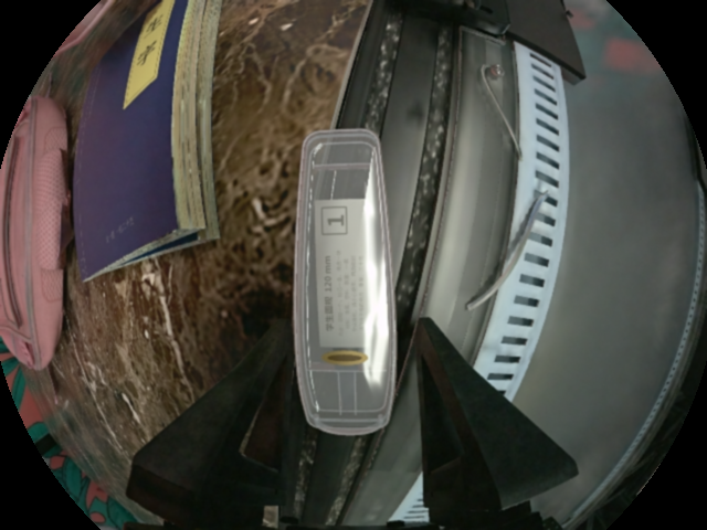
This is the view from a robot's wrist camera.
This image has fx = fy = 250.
Operator: How much lateral travel brings the tool tip in line with the purple-blue book at 126,170, in cm?
Robot: Should be 10.6 cm to the left.
Operator: Which is closer to the hand's fingertips, the spot at pixel 272,204 or the spot at pixel 217,13?
Robot: It's the spot at pixel 272,204 that's closer.
Operator: Sideways move to line up with the spot at pixel 313,7, please. (in cm)
Robot: Approximately 2.6 cm to the left.
Operator: Report the distance the purple-blue book at 126,170 lies ahead of the fingertips along the gripper's heading. (in cm)
Robot: That'd be 2.3 cm.
